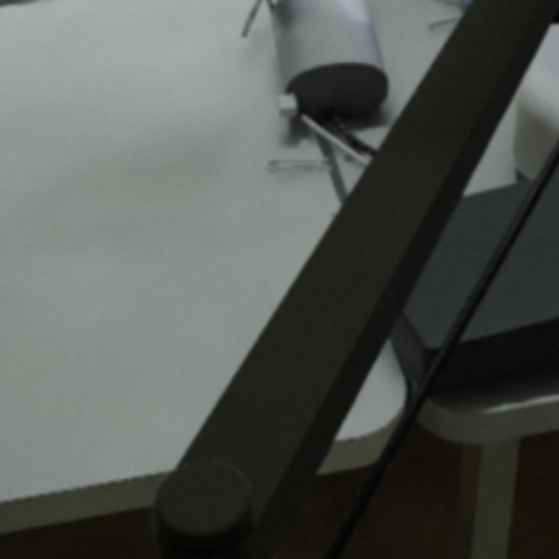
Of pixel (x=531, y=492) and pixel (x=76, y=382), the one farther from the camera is pixel (x=531, y=492).
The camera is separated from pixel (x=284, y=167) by 89 centimeters.
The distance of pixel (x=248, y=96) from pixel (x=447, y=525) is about 76 centimeters.
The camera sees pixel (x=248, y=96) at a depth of 96 centimeters.
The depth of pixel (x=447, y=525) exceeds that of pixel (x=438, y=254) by 80 centimeters.
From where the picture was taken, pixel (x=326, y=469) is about 75 centimeters away.
